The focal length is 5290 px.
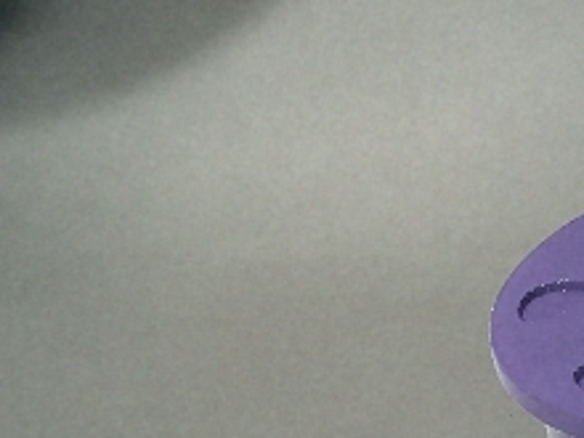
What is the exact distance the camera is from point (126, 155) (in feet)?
2.82

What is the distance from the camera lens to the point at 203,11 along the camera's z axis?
0.91 meters

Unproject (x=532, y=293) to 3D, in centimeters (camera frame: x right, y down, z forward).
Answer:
(3.0, 0.9, 66.6)

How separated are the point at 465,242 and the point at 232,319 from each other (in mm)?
38

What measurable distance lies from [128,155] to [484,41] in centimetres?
6.2

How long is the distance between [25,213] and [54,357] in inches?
2.11

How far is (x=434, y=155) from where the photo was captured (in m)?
0.84

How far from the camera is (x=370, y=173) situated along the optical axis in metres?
0.83

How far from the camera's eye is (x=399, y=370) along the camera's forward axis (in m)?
0.77

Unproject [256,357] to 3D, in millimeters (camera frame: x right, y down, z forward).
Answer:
(-5, 20, 785)

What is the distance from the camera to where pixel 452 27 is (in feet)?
2.88

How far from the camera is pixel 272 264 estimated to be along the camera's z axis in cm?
81.2

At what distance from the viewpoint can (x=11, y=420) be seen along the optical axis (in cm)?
78.2

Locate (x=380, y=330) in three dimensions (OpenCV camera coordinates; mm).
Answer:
(13, 17, 784)

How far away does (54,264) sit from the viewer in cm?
82.8
